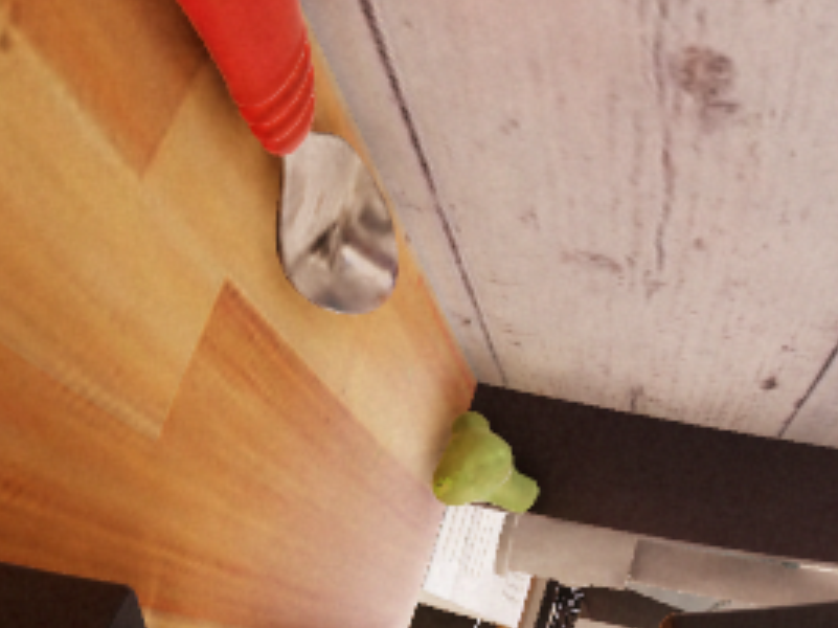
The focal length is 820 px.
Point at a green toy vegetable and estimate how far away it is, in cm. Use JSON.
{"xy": [481, 472], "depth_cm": 26.3}
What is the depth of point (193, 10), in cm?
10.4
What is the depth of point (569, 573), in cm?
41.7
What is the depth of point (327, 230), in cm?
16.8
